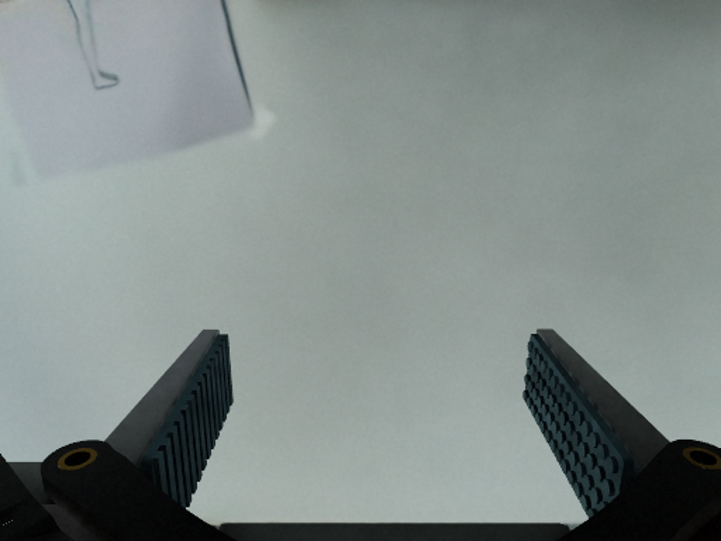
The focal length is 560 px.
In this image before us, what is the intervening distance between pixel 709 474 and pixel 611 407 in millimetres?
30

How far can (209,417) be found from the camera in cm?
14.1

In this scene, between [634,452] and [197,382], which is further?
[197,382]

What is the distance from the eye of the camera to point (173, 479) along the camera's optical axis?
113 mm

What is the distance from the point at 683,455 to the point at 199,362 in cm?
10.7

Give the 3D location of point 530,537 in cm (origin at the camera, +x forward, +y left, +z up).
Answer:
(8.3, -2.5, -4.0)

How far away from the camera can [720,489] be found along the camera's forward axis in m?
0.086

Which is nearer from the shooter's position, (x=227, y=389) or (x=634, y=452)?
(x=634, y=452)

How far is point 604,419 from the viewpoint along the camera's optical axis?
0.116 metres

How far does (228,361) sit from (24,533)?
83mm

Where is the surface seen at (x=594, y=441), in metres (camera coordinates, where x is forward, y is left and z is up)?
(0.114, -0.048, -0.035)

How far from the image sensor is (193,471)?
12.6cm

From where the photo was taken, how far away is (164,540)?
76mm

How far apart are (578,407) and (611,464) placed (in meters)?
0.020

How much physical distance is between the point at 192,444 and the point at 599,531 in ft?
0.281

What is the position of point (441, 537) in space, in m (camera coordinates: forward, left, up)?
(0.083, -0.012, -0.040)

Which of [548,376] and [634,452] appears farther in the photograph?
[548,376]

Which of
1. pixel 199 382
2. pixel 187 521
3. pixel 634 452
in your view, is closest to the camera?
pixel 187 521

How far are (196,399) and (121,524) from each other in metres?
0.051

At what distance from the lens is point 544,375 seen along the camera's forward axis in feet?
0.488

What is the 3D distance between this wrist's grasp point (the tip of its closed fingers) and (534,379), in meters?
0.049

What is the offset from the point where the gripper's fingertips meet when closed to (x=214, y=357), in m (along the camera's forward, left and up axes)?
(-0.032, 0.043, 0.002)

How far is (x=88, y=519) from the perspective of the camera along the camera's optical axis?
8.3 cm

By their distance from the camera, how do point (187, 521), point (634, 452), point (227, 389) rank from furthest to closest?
1. point (227, 389)
2. point (634, 452)
3. point (187, 521)

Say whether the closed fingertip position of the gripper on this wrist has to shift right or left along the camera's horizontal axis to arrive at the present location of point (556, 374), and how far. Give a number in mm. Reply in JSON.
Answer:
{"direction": "right", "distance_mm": 44}

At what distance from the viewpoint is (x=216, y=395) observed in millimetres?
146
